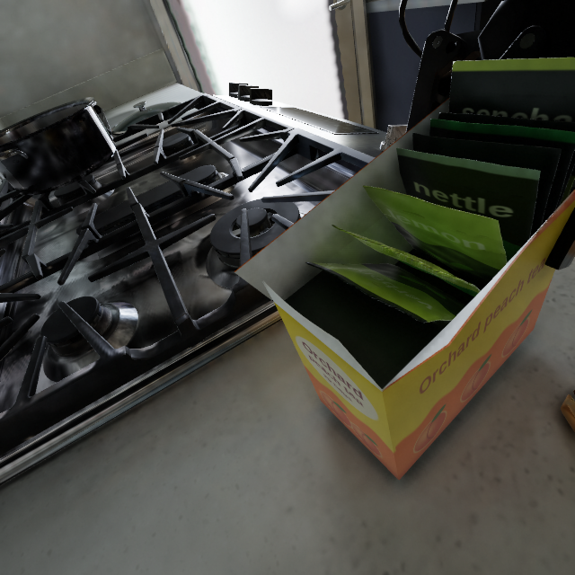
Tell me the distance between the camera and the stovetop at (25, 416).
about 10 inches
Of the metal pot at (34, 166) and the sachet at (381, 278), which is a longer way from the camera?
the metal pot
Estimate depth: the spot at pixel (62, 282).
about 15 inches
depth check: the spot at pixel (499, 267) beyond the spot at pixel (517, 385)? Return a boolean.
false
